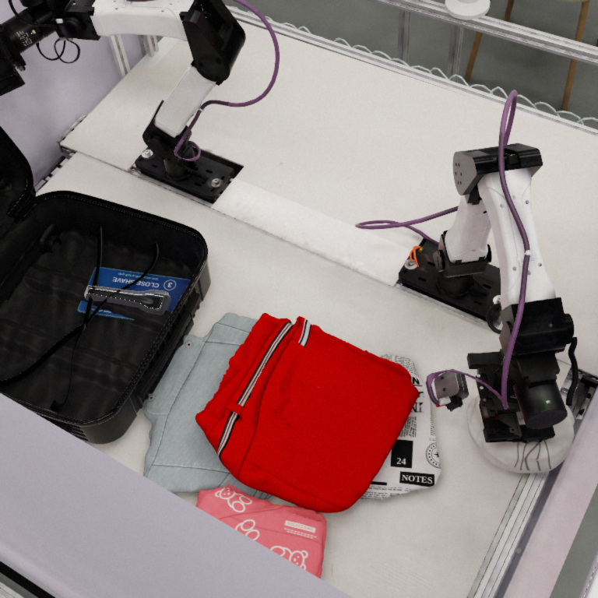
Is the camera more than 0.6 m away from the red folded garment near [287, 391]?
Options: No | Yes
Yes
Okay, the spot at pixel [345, 88] versus the spot at pixel [471, 416]: which one's closer to the camera?
Options: the spot at pixel [471, 416] | the spot at pixel [345, 88]
the spot at pixel [471, 416]
Looking at this photo, is the spot at pixel [55, 394] farther from the camera than the spot at pixel [167, 167]?
Options: Yes | No
No
Depth to the spot at pixel [15, 160], please.
Options: 0.85 m | 1.56 m | 0.46 m
1.56 m
